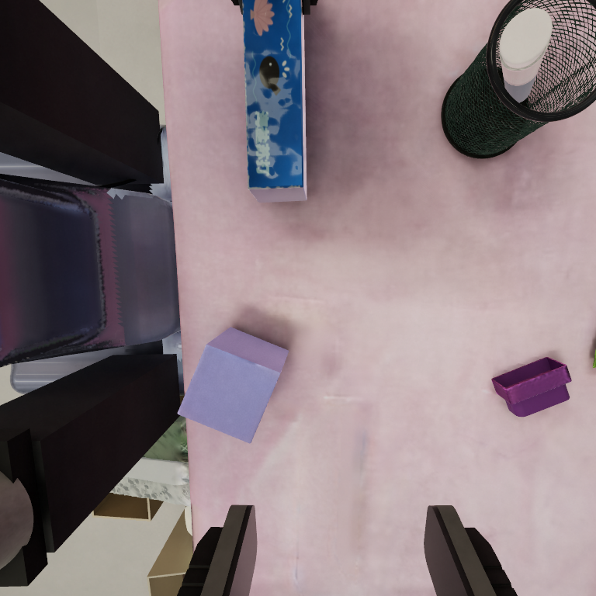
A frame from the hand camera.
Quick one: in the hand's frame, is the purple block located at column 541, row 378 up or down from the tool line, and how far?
Down by 6.1 centimetres.
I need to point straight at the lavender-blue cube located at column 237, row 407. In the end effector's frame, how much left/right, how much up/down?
Left by 7.8 centimetres, down by 6.4 centimetres.
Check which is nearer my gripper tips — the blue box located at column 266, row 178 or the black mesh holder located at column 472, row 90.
The blue box.
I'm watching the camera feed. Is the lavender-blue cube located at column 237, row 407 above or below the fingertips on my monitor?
Above.
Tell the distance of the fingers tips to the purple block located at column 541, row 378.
~30.2 centimetres.
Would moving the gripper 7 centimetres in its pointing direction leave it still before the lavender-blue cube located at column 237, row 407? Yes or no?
Yes.
